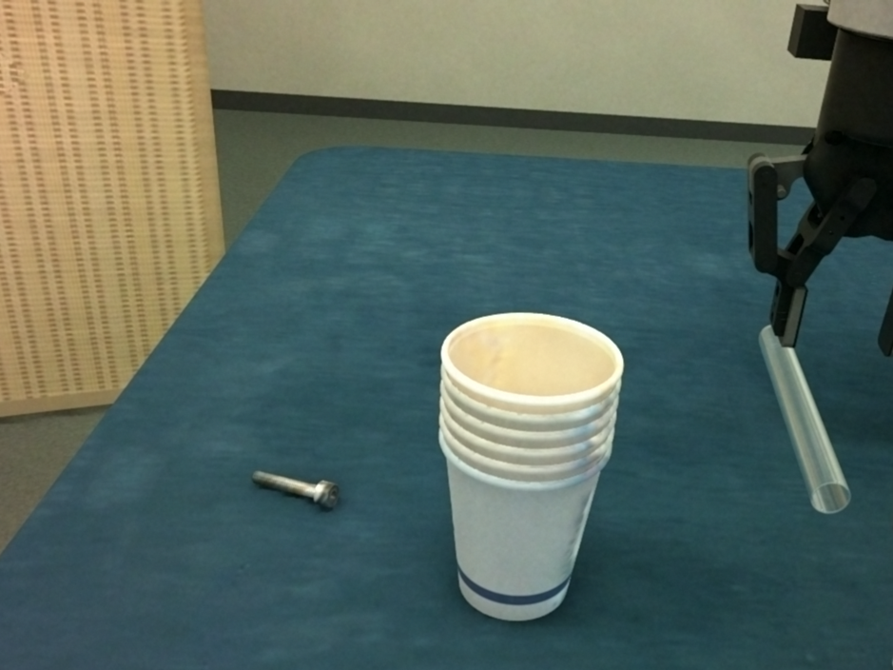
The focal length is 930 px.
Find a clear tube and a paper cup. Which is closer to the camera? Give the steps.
Clear tube: pixel (820, 471), depth ≈ 50.9 cm
Paper cup: pixel (516, 350), depth ≈ 41.9 cm
Compare the depths: 41.9 < 50.9
Answer: paper cup
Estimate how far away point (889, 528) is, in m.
0.502
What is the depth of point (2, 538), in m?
1.532
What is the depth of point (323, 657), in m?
0.396
